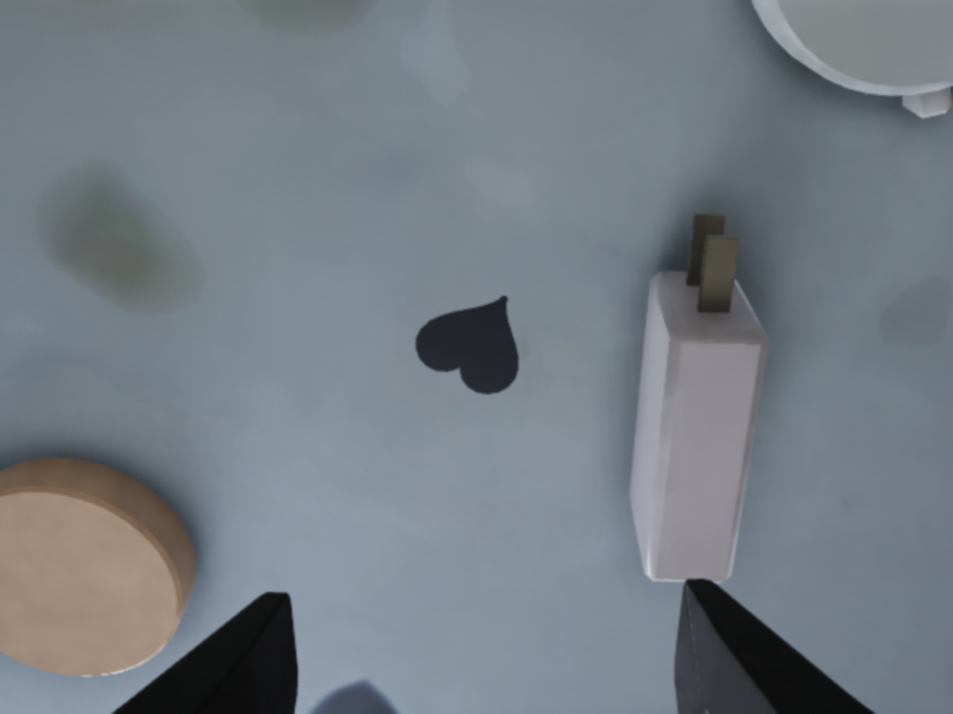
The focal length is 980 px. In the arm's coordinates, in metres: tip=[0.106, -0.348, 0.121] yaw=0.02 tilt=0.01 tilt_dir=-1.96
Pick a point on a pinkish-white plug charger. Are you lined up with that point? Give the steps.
Pinkish-white plug charger: pixel (673, 467)
Spot straight below the gripper: (496, 281)
Offset right in the image ~ 0.034 m
Offset up in the image ~ -0.026 m
Image right, in the arm's axes = (cos(yaw), sin(yaw)) = (cos(0.02), sin(0.02)) = (1.000, 0.020)
Image up, in the arm's axes = (-sin(yaw), cos(yaw)) = (-0.020, 1.000)
Move = offset right * image right + offset up * image up = 0.034 * (1.000, 0.020) + (-0.026) * (-0.020, 1.000) = (0.035, -0.025) m
Goal = tip + move = (0.106, -0.348) + (0.035, -0.025) = (0.141, -0.373) m
Length of the move = sqrt(0.035**2 + (-0.025)**2) = 0.043 m
Lined up (within 0.02 m)? 0.043 >= 0.02, so no
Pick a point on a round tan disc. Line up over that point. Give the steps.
Round tan disc: pixel (99, 616)
Spot straight below the gripper: (496, 281)
Offset right in the image ~ -0.094 m
Offset up in the image ~ -0.082 m
Image right, in the arm's axes = (cos(yaw), sin(yaw)) = (cos(0.02), sin(0.02)) = (1.000, 0.020)
Image up, in the arm's axes = (-sin(yaw), cos(yaw)) = (-0.020, 1.000)
Move = offset right * image right + offset up * image up = -0.094 * (1.000, 0.020) + (-0.082) * (-0.020, 1.000) = (-0.092, -0.084) m
Goal = tip + move = (0.106, -0.348) + (-0.092, -0.084) = (0.014, -0.432) m
Length of the move = sqrt((-0.092)**2 + (-0.084)**2) = 0.125 m
Lined up before the move (within 0.02 m)? 0.125 >= 0.02, so no
